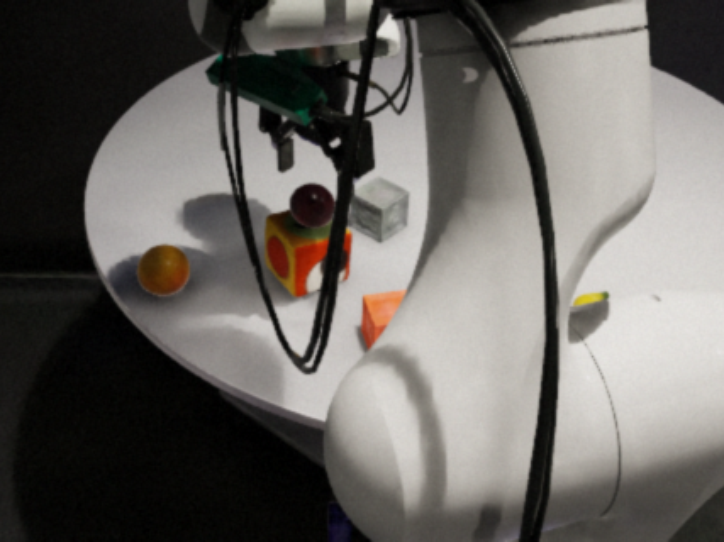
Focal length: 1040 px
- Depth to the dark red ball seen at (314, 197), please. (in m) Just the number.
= 1.177
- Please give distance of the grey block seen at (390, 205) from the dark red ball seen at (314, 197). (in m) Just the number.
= 0.154
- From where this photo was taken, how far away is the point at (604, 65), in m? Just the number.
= 0.460
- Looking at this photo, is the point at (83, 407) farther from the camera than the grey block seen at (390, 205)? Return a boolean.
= True
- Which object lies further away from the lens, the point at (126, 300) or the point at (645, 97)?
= point at (126, 300)
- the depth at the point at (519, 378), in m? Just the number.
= 0.474
